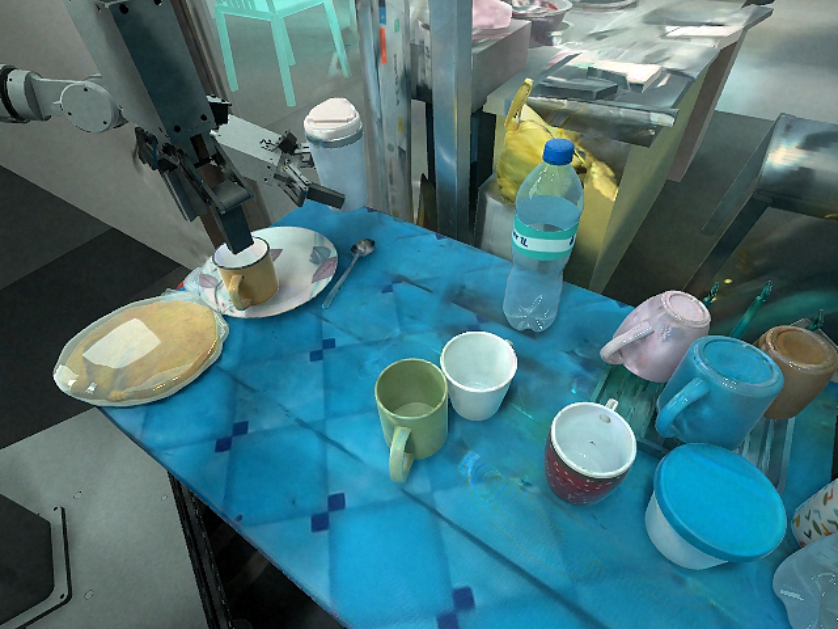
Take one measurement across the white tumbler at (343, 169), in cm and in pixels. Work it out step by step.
Physical size ≈ 7.5 cm
Edges: (318, 173), (365, 166)
Size in pixels = √((365 − 318)² + (173 − 166)²) = 48 px
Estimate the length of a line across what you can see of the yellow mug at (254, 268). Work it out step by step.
Physical size ≈ 7.9 cm
Edges: (222, 280), (273, 262)
Size in pixels = √((273 − 222)² + (280 − 262)²) = 54 px
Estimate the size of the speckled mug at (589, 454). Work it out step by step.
Physical size ≈ 10.4 cm
Edges: (583, 402), (595, 504)
Size in pixels = √((595 − 583)² + (504 − 402)²) = 103 px
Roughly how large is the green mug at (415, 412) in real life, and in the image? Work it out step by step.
Physical size ≈ 11.9 cm
Edges: (405, 359), (424, 458)
Size in pixels = √((424 − 405)² + (458 − 359)²) = 101 px
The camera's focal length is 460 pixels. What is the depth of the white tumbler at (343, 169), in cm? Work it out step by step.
Depth = focal length × physical size / size in pixels = 460 × 7.5 / 48 = 71.9 cm
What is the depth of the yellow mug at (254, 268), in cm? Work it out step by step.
Depth = focal length × physical size / size in pixels = 460 × 7.9 / 54 = 67.3 cm
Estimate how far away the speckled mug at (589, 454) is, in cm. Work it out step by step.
Depth = focal length × physical size / size in pixels = 460 × 10.4 / 103 = 46.4 cm
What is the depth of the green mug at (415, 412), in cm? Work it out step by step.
Depth = focal length × physical size / size in pixels = 460 × 11.9 / 101 = 54.2 cm
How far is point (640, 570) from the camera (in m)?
0.454
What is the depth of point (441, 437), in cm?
53.5
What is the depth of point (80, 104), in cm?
57.9
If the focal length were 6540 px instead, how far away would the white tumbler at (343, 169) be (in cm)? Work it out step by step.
Depth = focal length × physical size / size in pixels = 6540 × 7.5 / 48 = 1021.9 cm
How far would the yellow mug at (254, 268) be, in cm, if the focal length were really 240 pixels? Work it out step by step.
Depth = focal length × physical size / size in pixels = 240 × 7.9 / 54 = 35.1 cm
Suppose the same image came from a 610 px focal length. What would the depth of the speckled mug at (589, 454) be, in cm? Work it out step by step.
Depth = focal length × physical size / size in pixels = 610 × 10.4 / 103 = 61.6 cm
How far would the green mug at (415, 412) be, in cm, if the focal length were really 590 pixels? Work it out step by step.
Depth = focal length × physical size / size in pixels = 590 × 11.9 / 101 = 69.5 cm
